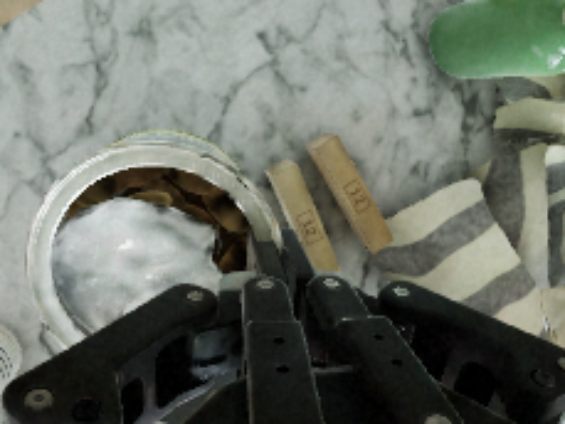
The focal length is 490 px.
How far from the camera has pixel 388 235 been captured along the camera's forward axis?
0.29m

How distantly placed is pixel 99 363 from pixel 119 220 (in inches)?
2.93

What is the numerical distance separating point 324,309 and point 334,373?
0.02 m

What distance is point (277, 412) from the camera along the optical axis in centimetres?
7.6

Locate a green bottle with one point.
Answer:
(524, 16)

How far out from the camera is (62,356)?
88mm

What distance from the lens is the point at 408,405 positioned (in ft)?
0.26

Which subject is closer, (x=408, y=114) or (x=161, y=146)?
(x=161, y=146)

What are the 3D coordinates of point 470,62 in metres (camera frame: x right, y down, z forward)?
(0.111, -0.084, 0.263)

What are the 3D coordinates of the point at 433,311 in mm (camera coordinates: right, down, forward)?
(38, 25, 118)

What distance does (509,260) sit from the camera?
0.931ft

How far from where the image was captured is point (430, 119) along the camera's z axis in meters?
0.31

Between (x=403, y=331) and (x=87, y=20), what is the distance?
0.24 metres

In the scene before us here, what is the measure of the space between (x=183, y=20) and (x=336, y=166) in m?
0.12

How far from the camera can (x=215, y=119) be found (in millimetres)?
282

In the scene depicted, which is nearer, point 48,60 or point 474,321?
point 474,321

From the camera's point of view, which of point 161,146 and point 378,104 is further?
point 378,104

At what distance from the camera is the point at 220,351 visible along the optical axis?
4.64 inches
